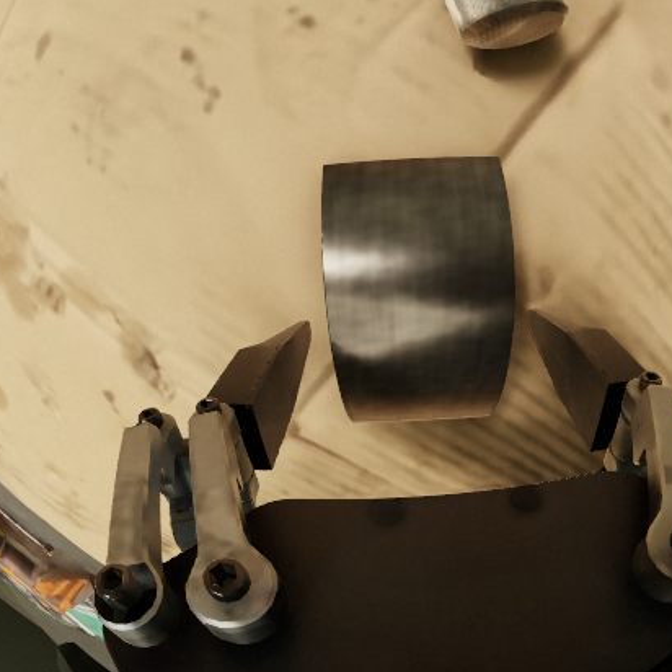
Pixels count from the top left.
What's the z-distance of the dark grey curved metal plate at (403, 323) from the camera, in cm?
13.0 centimetres
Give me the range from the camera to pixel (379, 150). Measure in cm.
12.8 centimetres
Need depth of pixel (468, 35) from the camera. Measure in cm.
9.0 centimetres
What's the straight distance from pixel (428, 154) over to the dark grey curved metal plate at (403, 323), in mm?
61 millimetres
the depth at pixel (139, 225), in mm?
153 millimetres
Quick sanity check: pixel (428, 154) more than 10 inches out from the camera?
nope
